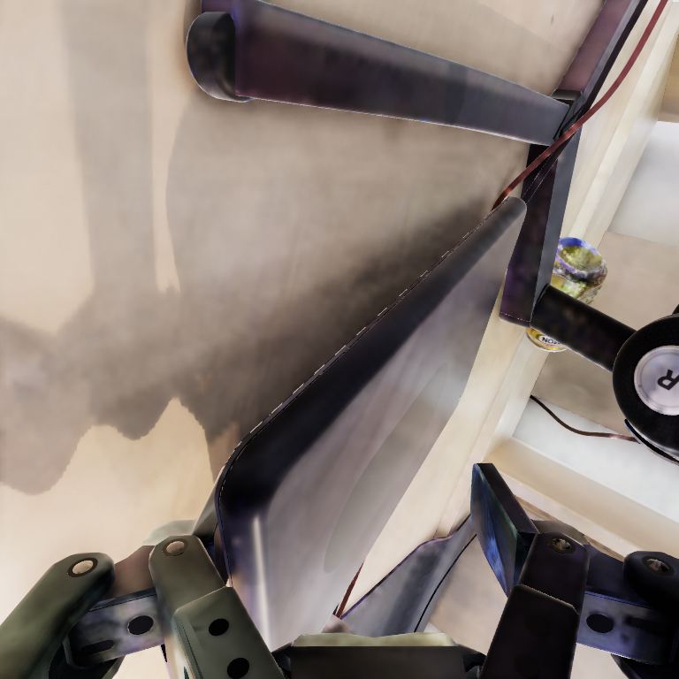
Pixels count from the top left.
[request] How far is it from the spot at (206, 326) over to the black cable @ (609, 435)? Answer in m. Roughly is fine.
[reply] ~0.60 metres
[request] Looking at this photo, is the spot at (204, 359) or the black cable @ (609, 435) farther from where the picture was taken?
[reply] The black cable @ (609, 435) is further away.
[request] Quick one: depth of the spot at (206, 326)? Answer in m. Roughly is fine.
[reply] Around 0.13 metres.
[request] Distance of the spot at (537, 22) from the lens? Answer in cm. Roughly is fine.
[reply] It's about 23 centimetres away.
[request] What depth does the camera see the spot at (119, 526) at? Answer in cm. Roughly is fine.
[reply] Roughly 13 centimetres from the viewpoint.
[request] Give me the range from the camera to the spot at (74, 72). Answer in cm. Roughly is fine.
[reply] It's about 8 centimetres away.
